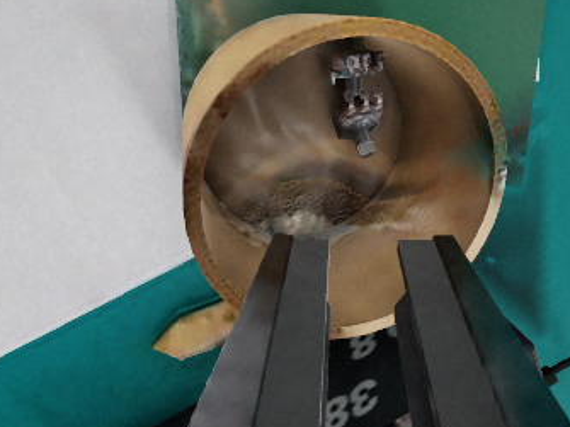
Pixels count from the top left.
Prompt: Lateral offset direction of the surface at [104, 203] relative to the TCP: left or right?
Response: left

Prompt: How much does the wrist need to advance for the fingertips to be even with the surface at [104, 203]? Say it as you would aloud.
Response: three inches

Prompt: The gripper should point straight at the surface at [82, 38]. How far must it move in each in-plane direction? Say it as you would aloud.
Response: three inches to the left, then two inches up

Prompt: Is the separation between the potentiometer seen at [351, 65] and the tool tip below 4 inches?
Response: yes

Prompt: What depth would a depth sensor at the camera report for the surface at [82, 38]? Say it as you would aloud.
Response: six inches

